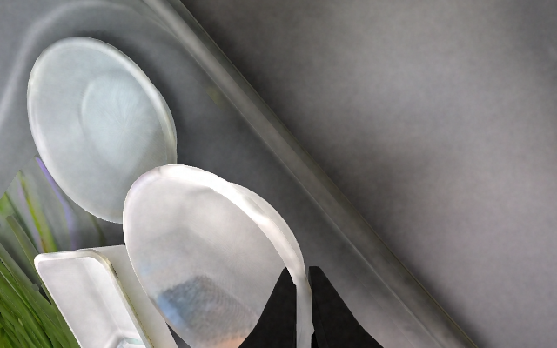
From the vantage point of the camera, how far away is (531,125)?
0.350 ft

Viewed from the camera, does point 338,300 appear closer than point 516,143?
Yes

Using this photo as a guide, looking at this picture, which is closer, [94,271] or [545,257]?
[545,257]

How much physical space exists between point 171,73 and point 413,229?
0.108 m

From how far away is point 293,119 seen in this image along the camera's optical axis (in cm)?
13.2

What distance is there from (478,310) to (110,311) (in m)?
0.188

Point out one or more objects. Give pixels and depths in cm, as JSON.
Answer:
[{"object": "dish", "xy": [121, 125], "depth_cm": 15.6}]

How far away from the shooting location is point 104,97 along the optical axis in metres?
0.155

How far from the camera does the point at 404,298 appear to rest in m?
0.109

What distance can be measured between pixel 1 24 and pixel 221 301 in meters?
0.132

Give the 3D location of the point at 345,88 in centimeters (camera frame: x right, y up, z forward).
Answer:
(2.2, 2.9, 12.2)

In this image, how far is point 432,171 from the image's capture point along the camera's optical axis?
0.398 feet

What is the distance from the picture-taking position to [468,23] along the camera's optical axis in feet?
0.339

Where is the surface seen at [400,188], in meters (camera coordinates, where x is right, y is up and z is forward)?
(0.043, -0.005, 0.127)

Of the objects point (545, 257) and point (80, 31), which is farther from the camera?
point (80, 31)

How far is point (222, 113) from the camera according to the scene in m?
0.139

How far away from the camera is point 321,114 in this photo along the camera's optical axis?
0.420 ft

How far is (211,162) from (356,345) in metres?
0.101
